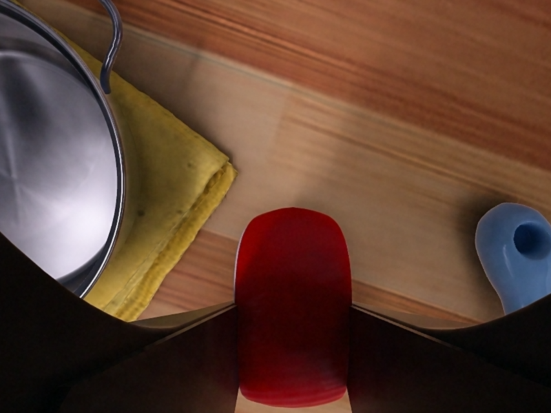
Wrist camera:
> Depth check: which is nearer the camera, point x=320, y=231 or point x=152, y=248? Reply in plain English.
Between point x=320, y=231 and point x=152, y=248, the lens is nearest to point x=320, y=231.
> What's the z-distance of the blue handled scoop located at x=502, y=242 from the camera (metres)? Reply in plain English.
By my estimate, the blue handled scoop located at x=502, y=242 is 0.124 metres from the camera.
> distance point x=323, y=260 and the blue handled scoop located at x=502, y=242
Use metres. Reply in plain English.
The 3D distance between point x=323, y=260 and the blue handled scoop located at x=502, y=242 comes to 0.067 metres.
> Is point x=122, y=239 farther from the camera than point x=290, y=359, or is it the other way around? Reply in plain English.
Of point x=122, y=239 and point x=290, y=359, the one with the larger depth is point x=122, y=239.
